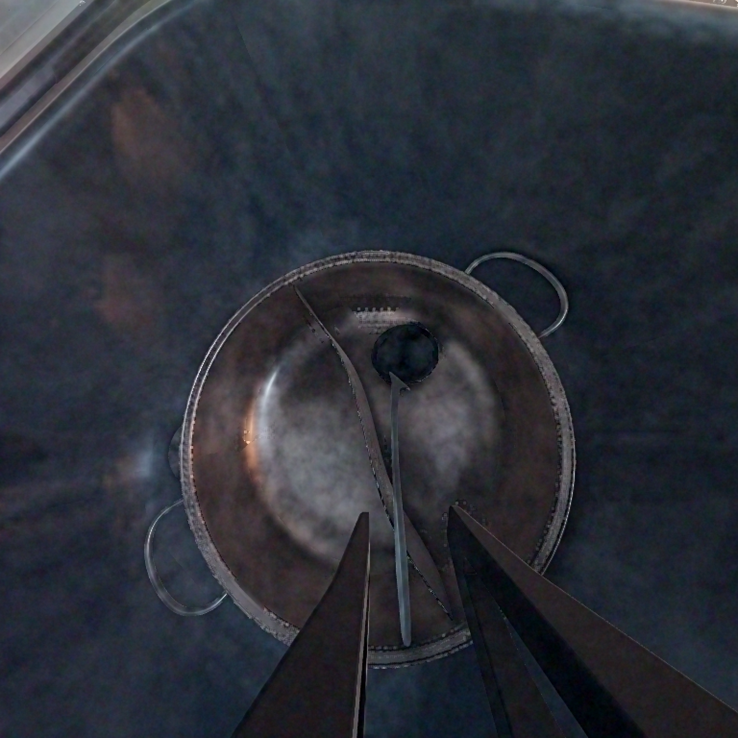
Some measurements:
Query: Tell me the distance from the viewpoint to the black disc located at [420, 349].
Result: ~255 mm
Query: How far back from the lens is the surface at [483, 533]?
Result: ~66 mm
Query: how far away is the surface at [561, 578] from the camera in this shot
Result: ~147 mm
